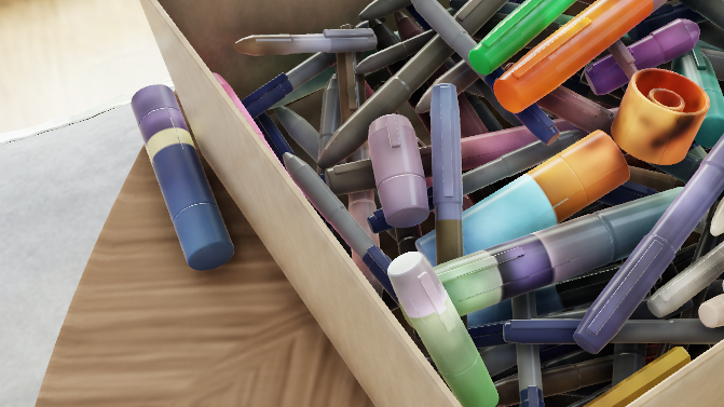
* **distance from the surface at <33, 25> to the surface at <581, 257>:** 61.9 in.
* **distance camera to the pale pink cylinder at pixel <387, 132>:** 13.0 in.
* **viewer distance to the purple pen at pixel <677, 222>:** 12.1 in.
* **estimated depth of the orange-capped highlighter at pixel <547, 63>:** 12.9 in.
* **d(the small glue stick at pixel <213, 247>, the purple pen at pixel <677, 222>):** 6.4 in.
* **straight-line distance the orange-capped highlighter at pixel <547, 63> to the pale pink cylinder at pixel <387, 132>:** 2.2 in.
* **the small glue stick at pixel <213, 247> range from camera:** 14.6 in.
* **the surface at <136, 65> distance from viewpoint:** 65.7 in.
